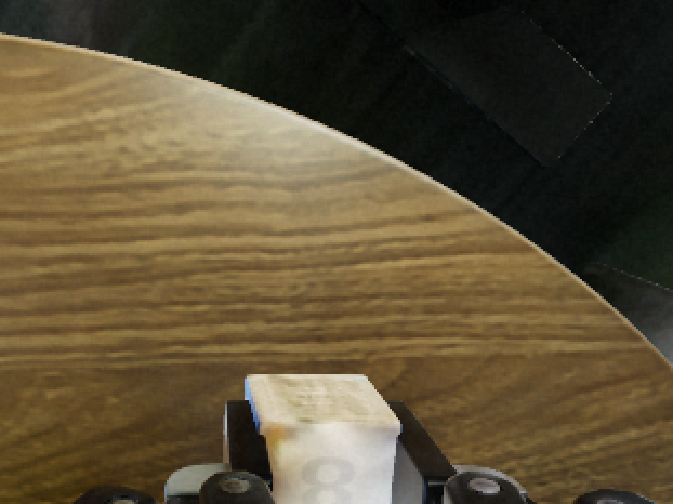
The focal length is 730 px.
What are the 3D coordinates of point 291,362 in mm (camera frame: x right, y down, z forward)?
(-16, 36, 237)

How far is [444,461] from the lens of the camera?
140mm

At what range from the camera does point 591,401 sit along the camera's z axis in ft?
0.854

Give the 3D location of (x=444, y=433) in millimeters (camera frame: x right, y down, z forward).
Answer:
(34, 61, 253)

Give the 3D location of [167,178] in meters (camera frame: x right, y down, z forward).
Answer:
(-0.052, -0.022, 0.218)

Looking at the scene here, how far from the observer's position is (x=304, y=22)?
123.2 cm

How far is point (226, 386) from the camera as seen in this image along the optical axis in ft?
0.770

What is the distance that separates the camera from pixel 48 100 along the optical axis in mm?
206

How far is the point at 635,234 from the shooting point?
4.679 ft

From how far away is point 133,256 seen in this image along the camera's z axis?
0.220 metres

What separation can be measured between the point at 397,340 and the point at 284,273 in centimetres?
4.3

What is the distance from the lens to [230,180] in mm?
222

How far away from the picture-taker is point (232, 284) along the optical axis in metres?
0.228
